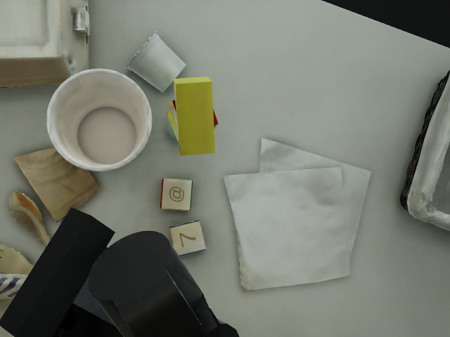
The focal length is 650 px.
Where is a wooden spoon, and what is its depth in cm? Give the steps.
Position in the image: (17, 208)
Edge pixels: (9, 195), (46, 233)
Apparent span = √((46 − 9)² + (233 − 195)²) = 53 px
Actual span ≈ 5.3 cm
Depth = focal length × actual span / apparent span = 650 × 5.3 / 53 = 65.0 cm
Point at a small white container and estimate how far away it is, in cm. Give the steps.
Position in the image: (161, 71)
Edge pixels: (144, 79), (170, 48)
Apparent span = √((170 − 144)² + (79 − 48)²) = 40 px
Actual span ≈ 4.0 cm
Depth = focal length × actual span / apparent span = 650 × 4.0 / 40 = 65.0 cm
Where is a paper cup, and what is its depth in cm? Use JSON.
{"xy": [96, 135], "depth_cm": 66.0}
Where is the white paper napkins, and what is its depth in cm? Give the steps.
Position in the image: (310, 246)
Edge pixels: (294, 147), (309, 284)
Apparent span = √((309 − 294)² + (284 − 147)²) = 138 px
Actual span ≈ 14.5 cm
Depth = focal length × actual span / apparent span = 650 × 14.5 / 138 = 68.3 cm
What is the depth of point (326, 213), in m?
0.687
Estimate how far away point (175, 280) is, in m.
0.392
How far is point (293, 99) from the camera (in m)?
0.696
